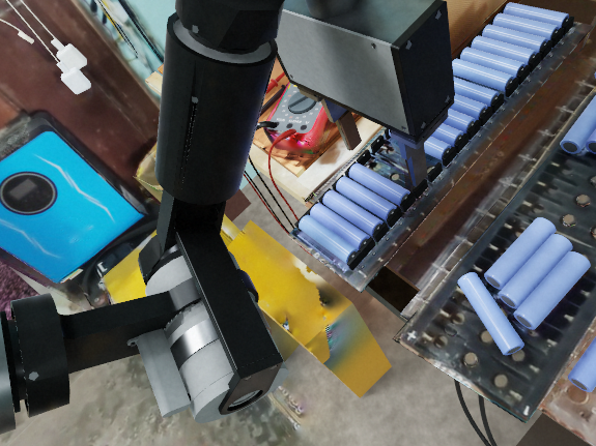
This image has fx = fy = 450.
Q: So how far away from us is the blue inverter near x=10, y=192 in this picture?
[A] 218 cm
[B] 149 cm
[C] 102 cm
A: C
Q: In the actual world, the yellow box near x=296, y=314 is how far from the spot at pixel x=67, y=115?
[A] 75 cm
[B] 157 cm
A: A
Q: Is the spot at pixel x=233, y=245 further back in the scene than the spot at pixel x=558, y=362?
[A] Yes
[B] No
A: A
